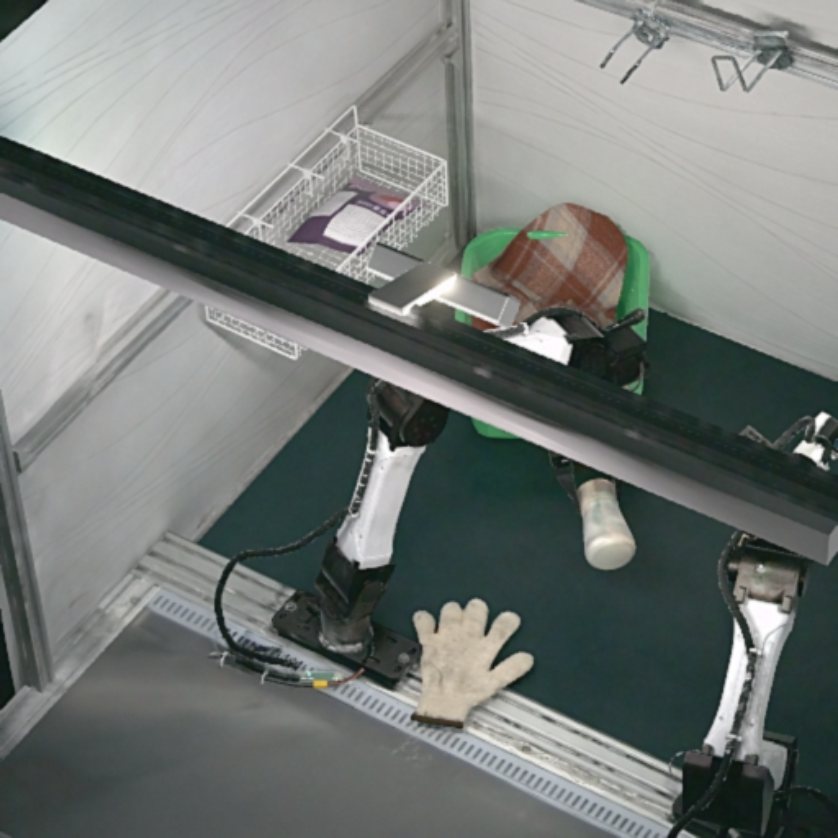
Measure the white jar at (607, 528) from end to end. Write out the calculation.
Real size ≈ 9.2 cm
Opposite edges: (605, 499), (611, 569)
Apparent size = √((611 − 605)² + (569 − 499)²) = 70 px
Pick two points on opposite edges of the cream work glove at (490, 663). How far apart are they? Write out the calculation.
Real size ≈ 14.3 cm
Opposite edges: (420, 662), (531, 664)
Apparent size = √((531 − 420)² + (664 − 662)²) = 111 px
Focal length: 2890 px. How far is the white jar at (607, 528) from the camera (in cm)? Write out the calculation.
Distance from the camera = focal length × real size ÷ apparent size = 2890 × 9.2 ÷ 70 = 379.8 cm
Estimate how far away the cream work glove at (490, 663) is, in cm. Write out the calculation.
Distance from the camera = focal length × real size ÷ apparent size = 2890 × 14.3 ÷ 111 = 372.3 cm
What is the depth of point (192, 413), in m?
3.89
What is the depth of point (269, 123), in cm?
378.3
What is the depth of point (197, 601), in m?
3.85
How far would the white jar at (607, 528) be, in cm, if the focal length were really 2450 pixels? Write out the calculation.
Distance from the camera = focal length × real size ÷ apparent size = 2450 × 9.2 ÷ 70 = 322.0 cm
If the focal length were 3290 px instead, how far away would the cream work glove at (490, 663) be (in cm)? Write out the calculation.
Distance from the camera = focal length × real size ÷ apparent size = 3290 × 14.3 ÷ 111 = 423.8 cm
